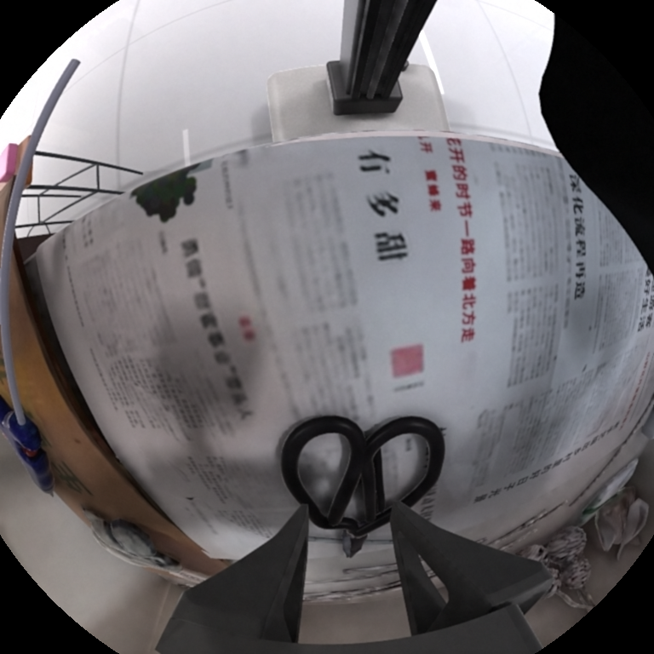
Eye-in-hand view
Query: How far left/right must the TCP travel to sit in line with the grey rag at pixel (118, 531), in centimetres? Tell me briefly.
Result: Approximately 20 centimeters to the left.
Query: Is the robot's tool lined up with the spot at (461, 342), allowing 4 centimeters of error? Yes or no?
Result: No.
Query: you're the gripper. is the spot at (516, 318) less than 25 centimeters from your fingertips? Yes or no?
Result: Yes.
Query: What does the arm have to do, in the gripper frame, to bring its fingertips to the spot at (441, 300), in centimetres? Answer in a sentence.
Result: Move the gripper 4 centimeters to the right, 9 centimeters up and 1 centimeter forward.
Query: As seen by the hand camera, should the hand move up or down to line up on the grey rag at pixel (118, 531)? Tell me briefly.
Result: Down, in the image.
